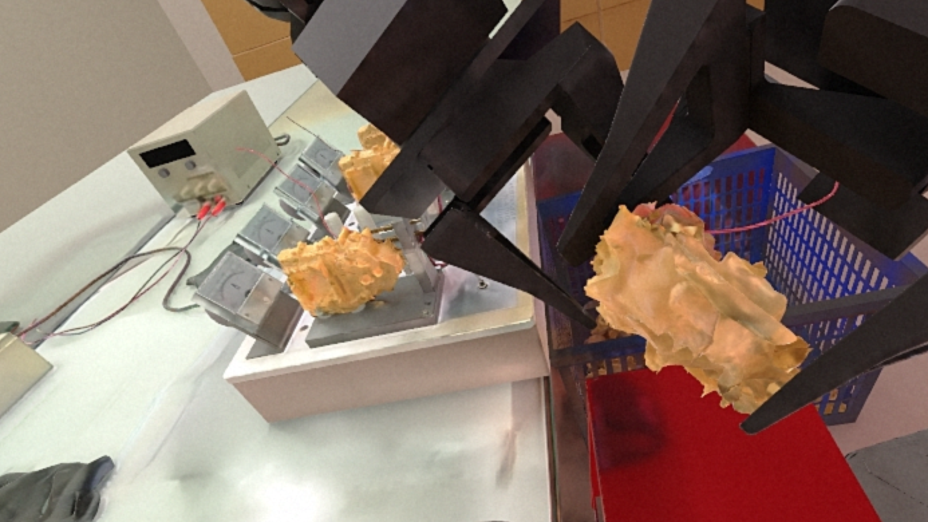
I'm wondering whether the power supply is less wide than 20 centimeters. No
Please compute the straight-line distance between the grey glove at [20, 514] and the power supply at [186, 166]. They're about 68.3 centimeters apart.
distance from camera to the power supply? 92.5 centimeters from the camera.
